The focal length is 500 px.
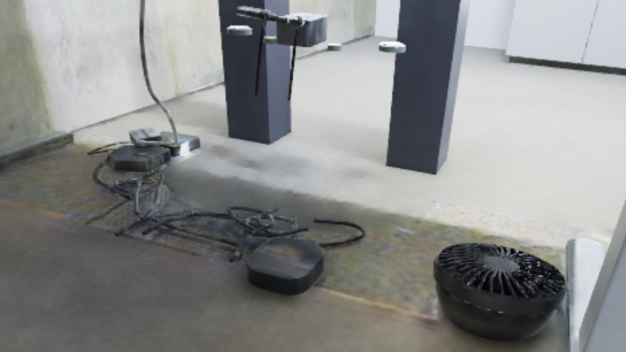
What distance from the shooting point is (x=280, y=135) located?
1578 mm

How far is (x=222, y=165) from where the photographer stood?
1373mm

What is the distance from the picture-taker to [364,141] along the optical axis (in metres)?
1.58

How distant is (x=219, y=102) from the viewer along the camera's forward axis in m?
1.96

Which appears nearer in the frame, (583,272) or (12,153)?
(583,272)

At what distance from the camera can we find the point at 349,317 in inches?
30.58

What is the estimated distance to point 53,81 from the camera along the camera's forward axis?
4.980 ft

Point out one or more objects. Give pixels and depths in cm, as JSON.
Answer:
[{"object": "black fan", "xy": [525, 298], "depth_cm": 67.4}]

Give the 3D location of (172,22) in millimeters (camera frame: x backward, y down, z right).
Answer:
(-1908, -516, -479)

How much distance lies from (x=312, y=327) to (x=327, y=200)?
46.0 cm

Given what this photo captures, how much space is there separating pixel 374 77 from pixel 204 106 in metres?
0.90

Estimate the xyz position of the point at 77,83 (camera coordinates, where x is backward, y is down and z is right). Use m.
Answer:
(-1.588, -0.251, -0.680)

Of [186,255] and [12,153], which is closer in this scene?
[186,255]

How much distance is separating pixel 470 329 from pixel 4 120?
1288 mm

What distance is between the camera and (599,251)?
904mm

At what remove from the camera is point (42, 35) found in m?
1.48

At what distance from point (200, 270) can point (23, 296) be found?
0.28 m
